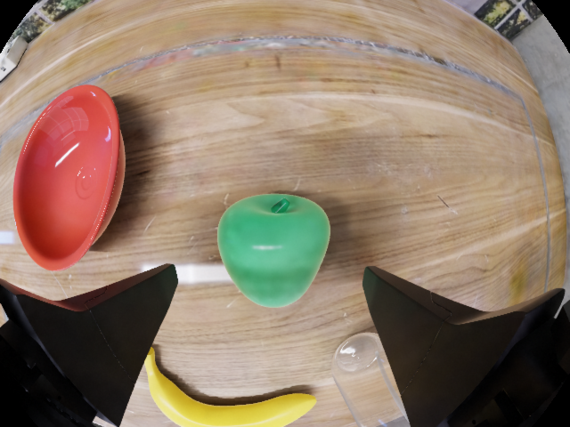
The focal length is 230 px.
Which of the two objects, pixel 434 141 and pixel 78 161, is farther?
pixel 434 141

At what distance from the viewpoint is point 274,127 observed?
0.186 meters

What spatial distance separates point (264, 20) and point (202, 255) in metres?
0.264

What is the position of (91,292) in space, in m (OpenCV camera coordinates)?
(-0.065, 0.026, 0.052)

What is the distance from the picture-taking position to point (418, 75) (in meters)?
0.209

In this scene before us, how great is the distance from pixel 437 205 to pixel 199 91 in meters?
0.265

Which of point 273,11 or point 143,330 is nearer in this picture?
point 143,330

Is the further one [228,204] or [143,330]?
[228,204]

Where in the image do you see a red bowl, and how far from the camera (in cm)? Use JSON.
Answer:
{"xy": [67, 169], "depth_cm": 15.5}

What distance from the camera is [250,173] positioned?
0.182m

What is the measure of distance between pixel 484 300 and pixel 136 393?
0.444m

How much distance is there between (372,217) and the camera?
7.48 inches

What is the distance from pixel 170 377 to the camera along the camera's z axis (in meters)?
0.162

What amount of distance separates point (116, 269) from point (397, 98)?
334 millimetres

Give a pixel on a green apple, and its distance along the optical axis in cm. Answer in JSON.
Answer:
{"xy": [277, 228], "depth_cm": 11.1}

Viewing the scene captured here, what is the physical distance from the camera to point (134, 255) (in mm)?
168

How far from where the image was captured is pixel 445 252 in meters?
0.197

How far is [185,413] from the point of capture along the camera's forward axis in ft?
0.436

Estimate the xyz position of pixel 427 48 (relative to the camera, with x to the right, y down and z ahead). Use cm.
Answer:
(20.7, -24.0, 21.7)
